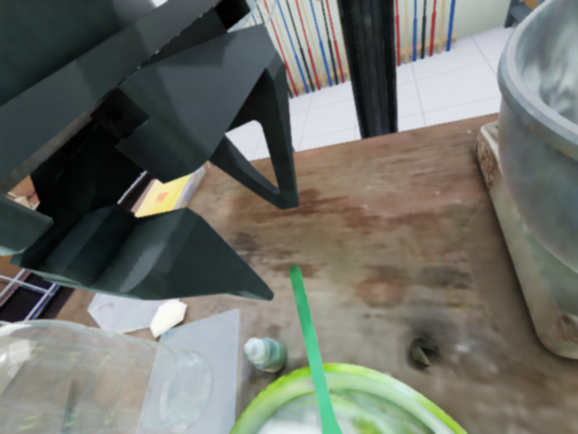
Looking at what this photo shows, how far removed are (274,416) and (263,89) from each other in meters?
0.191

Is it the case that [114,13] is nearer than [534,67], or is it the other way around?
[114,13]

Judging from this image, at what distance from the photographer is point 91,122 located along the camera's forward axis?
0.093 metres

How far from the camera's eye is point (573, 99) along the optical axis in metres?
0.158

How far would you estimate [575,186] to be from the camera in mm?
83

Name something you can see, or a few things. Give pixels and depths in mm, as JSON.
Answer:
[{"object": "small green dropper bottle", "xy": [275, 348], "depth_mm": 197}, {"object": "green spoon", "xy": [315, 363], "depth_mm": 137}]

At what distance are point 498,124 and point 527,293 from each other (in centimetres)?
12.6

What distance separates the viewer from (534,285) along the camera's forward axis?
157 millimetres

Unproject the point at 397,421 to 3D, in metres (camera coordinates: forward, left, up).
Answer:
(0.147, -0.069, -0.130)

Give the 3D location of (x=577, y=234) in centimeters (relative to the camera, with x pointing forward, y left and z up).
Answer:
(9.4, -11.7, -0.7)

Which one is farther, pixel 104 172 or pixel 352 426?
pixel 352 426

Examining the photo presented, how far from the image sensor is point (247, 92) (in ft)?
0.242

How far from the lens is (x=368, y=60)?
1.674 feet

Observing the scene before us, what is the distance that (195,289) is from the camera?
0.055 meters

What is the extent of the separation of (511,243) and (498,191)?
4.8 centimetres

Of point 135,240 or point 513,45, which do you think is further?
point 513,45

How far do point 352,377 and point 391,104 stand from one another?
620mm

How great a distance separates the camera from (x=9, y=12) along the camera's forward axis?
0.040m
